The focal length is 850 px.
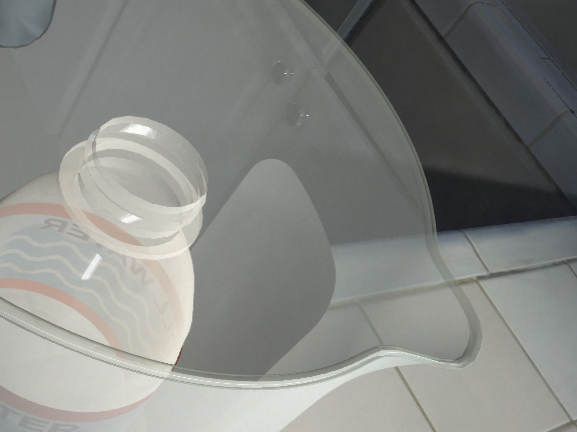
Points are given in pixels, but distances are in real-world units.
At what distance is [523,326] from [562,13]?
75.7 cm

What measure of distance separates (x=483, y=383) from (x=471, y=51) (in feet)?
1.607

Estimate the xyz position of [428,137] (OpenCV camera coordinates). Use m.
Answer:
(0.156, -0.088, 0.951)

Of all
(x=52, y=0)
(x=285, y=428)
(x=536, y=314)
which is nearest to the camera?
(x=52, y=0)

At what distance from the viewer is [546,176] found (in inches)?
33.43

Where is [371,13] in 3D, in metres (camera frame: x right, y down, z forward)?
(0.098, -0.240, 1.006)

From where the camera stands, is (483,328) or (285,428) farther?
(483,328)

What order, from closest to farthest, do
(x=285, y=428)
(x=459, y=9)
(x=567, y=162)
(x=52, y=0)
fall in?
(x=52, y=0)
(x=285, y=428)
(x=567, y=162)
(x=459, y=9)

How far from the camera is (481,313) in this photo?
0.525 m

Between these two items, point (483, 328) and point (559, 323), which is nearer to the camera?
point (483, 328)

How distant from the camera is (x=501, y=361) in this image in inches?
19.83

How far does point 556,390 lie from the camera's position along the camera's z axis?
513 mm

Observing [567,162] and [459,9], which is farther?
[459,9]

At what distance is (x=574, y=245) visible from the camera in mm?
644

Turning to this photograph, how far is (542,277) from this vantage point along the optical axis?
0.590 meters

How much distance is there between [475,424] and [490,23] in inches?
20.73

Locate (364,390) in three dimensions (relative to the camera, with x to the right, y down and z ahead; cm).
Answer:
(3.8, 8.8, 42.9)

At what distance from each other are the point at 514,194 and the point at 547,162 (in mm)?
58

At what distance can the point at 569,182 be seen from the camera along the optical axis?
2.662ft

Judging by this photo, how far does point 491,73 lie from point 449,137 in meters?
0.091

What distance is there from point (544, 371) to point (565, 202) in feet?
1.159

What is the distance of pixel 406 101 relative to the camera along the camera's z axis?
0.972 m

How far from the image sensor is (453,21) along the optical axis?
2.952 feet
